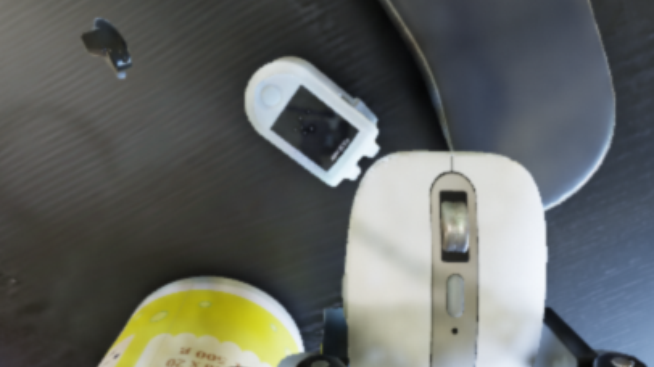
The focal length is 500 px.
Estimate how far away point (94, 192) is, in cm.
26.6
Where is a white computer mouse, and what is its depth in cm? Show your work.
Location: (409, 245)
Edge pixels: (343, 291), (544, 291)
Size in the image = 544 - 343 = 201 px
Actual size ~ 5.8 cm
Depth = focal length * actual size / size in the image = 500 * 5.8 / 201 = 14.4 cm
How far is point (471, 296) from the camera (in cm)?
13.7
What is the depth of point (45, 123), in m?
0.250
